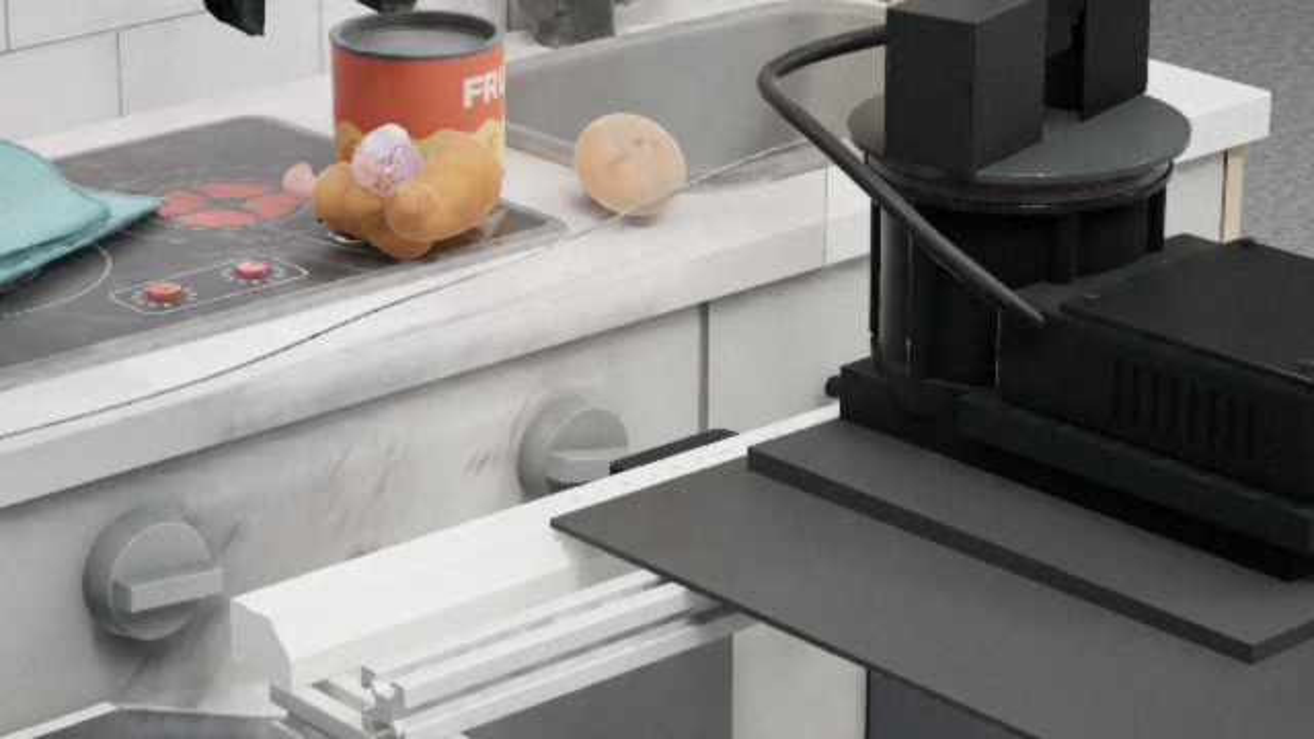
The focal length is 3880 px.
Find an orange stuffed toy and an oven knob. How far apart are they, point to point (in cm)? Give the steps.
Orange stuffed toy: at (403, 189), depth ≈ 132.8 cm
Oven knob: at (146, 598), depth ≈ 122.6 cm
Gap in the image plane ≈ 15.3 cm
Depth gap = 132.8 − 122.6 = 10.2 cm
Straight-line distance = √(gap in the image plane² + depth gap²) = √(15.3² + 10.2²) = 18.4 cm
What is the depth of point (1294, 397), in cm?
108.6
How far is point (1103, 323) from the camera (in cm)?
113.4
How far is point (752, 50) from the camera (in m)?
1.668
